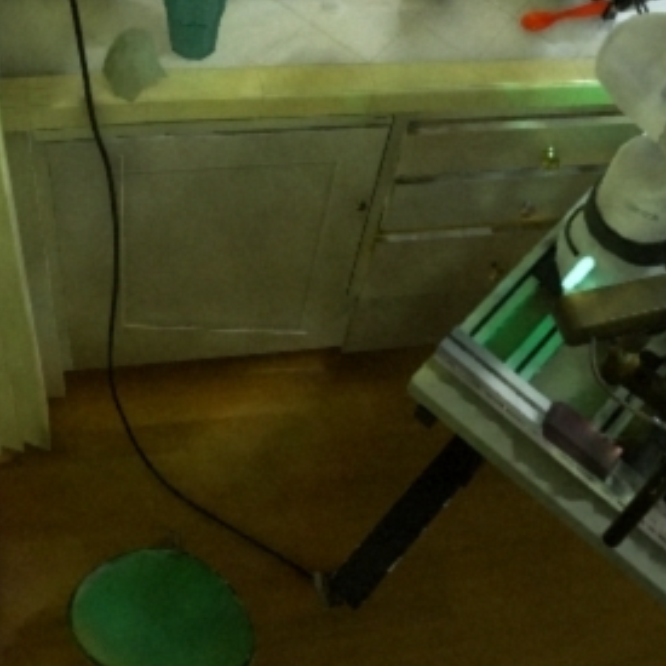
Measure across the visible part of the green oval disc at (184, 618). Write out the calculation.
Actual size: about 27.7 cm
Endpoints: (72, 618), (246, 618)
Apparent size = 246 - 72 = 174 px
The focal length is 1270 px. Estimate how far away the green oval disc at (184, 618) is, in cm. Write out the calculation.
Distance = focal length * actual size / apparent size = 1270 * 27.7 / 174 = 202.2 cm
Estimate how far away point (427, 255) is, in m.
2.163
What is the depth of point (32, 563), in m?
2.277
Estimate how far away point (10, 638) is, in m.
2.210
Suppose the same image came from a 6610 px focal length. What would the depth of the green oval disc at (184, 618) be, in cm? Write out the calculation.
Distance = focal length * actual size / apparent size = 6610 * 27.7 / 174 = 1052.3 cm
